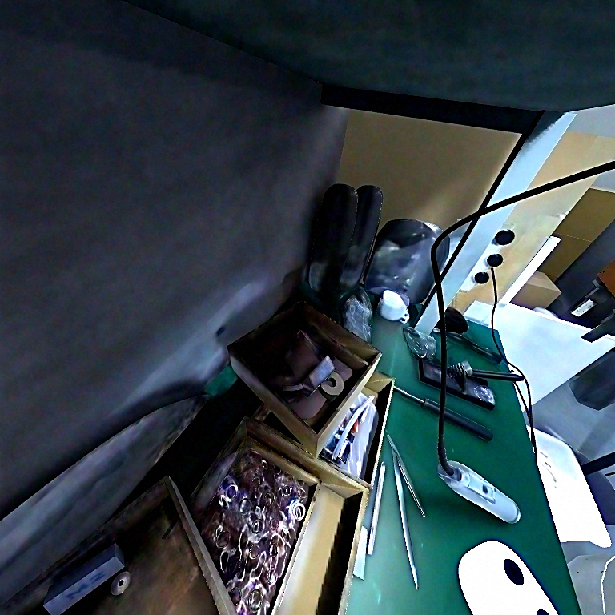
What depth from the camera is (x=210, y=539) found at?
0.289m

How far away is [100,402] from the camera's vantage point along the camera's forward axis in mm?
277

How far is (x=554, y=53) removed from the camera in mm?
147

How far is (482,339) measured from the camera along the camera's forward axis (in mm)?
710

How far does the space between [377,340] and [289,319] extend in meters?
0.274

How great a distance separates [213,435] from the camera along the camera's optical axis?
418mm

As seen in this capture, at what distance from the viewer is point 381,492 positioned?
1.243ft

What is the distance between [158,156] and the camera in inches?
9.39

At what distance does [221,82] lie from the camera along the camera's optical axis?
0.894 ft

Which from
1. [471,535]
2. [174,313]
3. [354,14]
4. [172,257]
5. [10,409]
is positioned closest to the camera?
[354,14]

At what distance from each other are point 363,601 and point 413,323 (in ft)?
1.929

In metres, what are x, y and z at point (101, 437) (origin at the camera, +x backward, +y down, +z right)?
(-0.295, 0.166, -0.262)

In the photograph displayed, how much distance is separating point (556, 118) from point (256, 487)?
0.720 metres

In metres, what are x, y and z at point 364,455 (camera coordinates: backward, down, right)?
(-0.413, 0.263, 0.102)

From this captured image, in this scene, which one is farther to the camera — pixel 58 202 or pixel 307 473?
pixel 307 473

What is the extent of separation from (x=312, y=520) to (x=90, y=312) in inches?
15.72

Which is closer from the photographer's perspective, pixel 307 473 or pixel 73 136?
pixel 73 136
